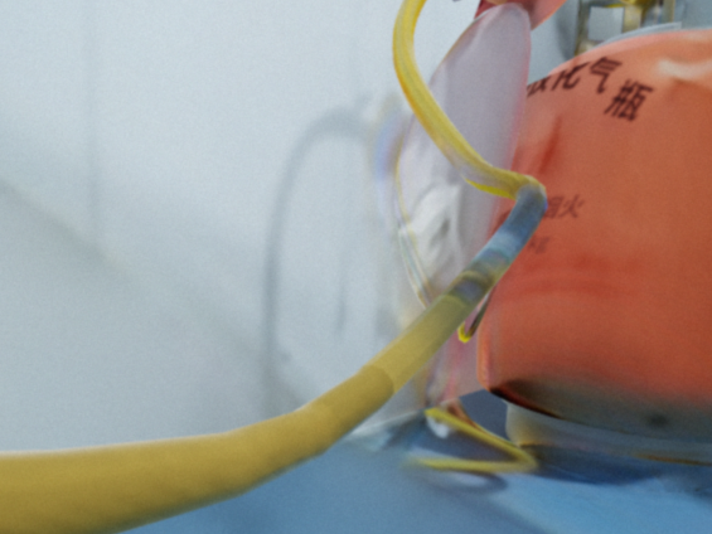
The distance between the lens and the spot at pixel <602, 82> is 612 mm.
The z-distance from the camera to the spot at pixel <487, 165> is 465 mm.
The spot at pixel <471, 285> is at a depth of 332 mm.
The estimated distance from the spot at pixel <471, 285> to the spot at pixel <487, 165> is 170 mm.
The real-world distance between the spot at pixel <678, 394> and the spot at pixel <602, 82> is approximately 346 mm.
Relative to the camera, the spot at pixel <678, 394> sits at a depth of 594 mm.
From the spot at pixel <235, 438> to the spot at pixel <657, 299> it is 556 mm.
